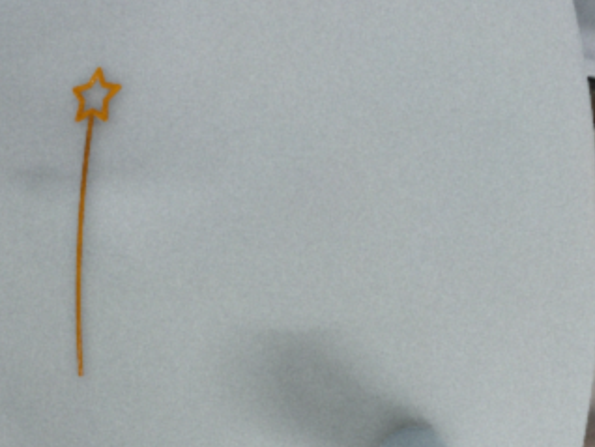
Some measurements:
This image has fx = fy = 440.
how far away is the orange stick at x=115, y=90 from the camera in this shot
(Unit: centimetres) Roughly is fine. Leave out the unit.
31
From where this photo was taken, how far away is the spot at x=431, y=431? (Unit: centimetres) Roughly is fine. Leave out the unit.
28
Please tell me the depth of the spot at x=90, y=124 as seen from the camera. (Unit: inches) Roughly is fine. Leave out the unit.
12
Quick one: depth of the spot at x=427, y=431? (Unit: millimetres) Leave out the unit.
274
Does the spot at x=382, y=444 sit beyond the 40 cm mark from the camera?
nope
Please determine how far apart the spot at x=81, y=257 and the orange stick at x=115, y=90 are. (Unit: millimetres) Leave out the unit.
130
